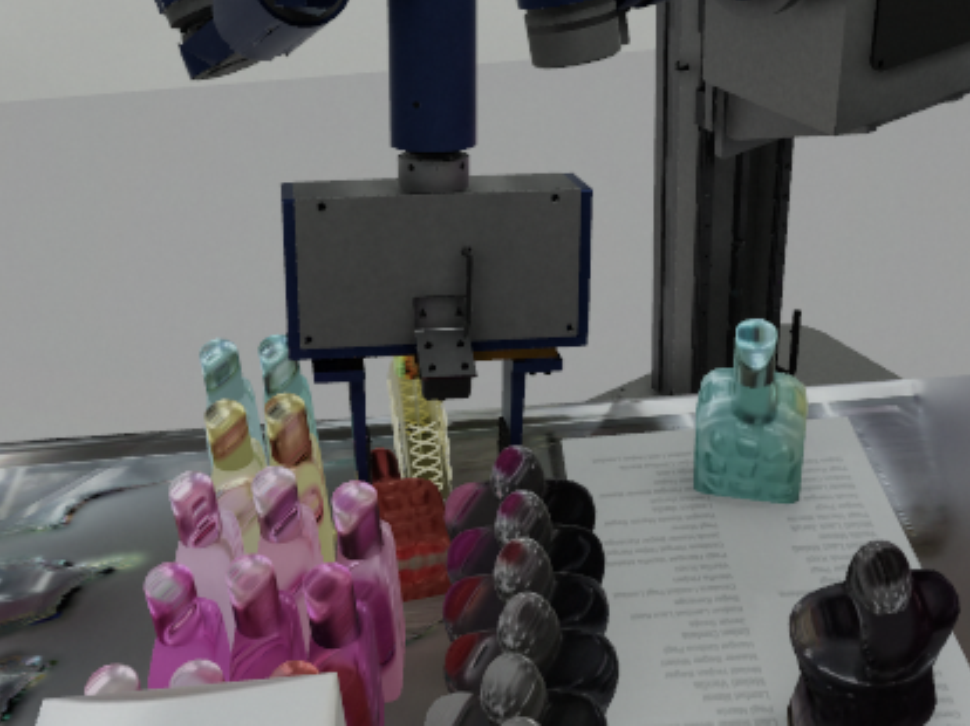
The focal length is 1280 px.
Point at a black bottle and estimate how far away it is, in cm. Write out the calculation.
Pixel: (870, 626)
Opposite edges: (789, 634), (948, 639)
Apparent size = √((948 - 789)² + (639 - 634)²) = 159 px
Physical size ≈ 7.1 cm
Distance = focal length · physical size / apparent size = 1280 · 7.1 / 159 = 57.2 cm
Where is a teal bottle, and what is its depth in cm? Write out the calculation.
Pixel: (736, 429)
Opposite edges: (696, 404), (805, 414)
Apparent size = √((805 - 696)² + (414 - 404)²) = 109 px
Physical size ≈ 5.8 cm
Distance = focal length · physical size / apparent size = 1280 · 5.8 / 109 = 68.1 cm
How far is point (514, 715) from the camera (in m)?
0.501
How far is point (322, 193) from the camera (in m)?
0.632
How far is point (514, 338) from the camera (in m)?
0.652
